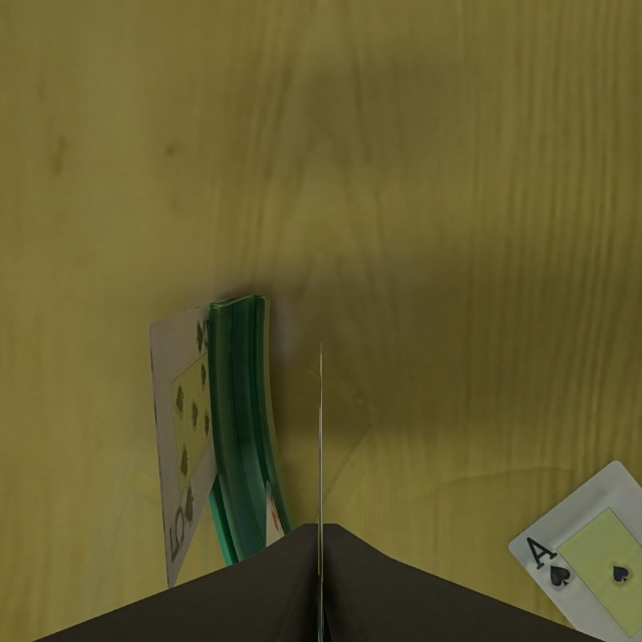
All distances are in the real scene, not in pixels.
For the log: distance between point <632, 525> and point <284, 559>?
23.6 centimetres
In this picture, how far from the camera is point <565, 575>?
23.7 centimetres
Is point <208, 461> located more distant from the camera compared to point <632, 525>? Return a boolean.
False
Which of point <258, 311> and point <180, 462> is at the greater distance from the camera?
Point <258, 311>
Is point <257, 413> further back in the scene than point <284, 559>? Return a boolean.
True
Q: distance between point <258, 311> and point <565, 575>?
18.2 centimetres
